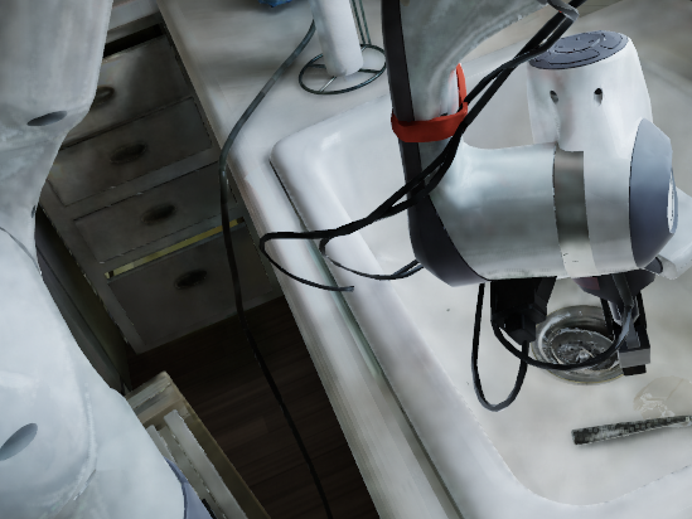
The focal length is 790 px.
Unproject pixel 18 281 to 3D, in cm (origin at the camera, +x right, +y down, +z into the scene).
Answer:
(-13.4, 0.9, 31.8)

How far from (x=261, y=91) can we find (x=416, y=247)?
22.34 inches

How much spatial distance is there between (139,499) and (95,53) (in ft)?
0.80

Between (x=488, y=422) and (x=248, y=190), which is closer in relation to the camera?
(x=488, y=422)

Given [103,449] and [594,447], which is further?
[594,447]

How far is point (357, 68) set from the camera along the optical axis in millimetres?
1048

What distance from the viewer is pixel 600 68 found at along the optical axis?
0.53 meters

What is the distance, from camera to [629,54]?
1.780 ft

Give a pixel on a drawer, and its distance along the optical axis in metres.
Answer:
[140, 151], 1.634 metres

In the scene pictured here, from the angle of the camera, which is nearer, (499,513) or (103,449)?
(103,449)

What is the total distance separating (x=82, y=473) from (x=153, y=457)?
14.5cm

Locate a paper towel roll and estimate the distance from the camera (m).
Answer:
[334, 14], 0.992 m

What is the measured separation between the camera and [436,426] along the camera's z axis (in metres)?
0.60

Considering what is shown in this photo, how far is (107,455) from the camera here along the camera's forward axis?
383 mm

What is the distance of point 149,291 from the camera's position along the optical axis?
1840mm

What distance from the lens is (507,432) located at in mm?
816

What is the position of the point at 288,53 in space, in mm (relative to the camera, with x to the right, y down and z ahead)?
(-86, -302, 1146)

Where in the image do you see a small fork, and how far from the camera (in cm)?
(595, 433), 78.5 cm

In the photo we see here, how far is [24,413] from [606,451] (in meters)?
0.63

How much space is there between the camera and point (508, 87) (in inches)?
38.23
